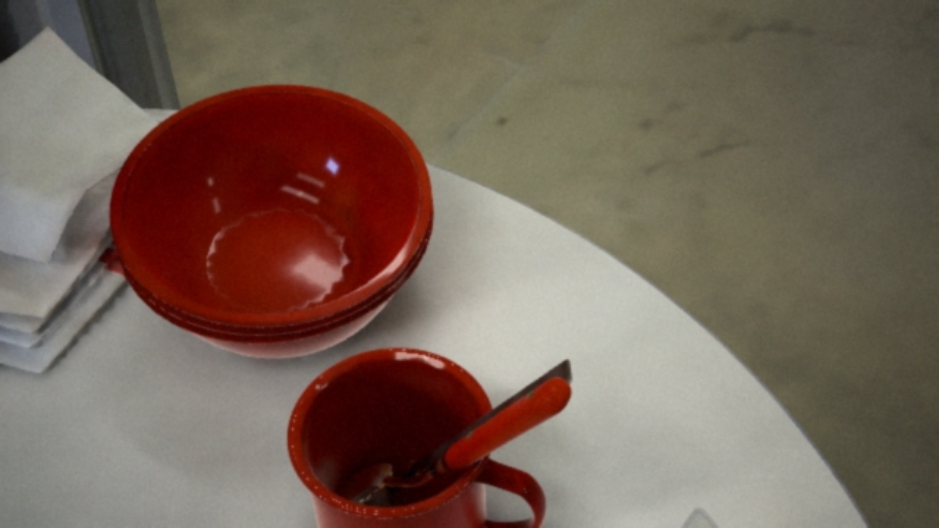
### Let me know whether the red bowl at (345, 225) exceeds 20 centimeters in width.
no

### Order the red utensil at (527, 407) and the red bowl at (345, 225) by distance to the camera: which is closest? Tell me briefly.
The red utensil, by the look of it.

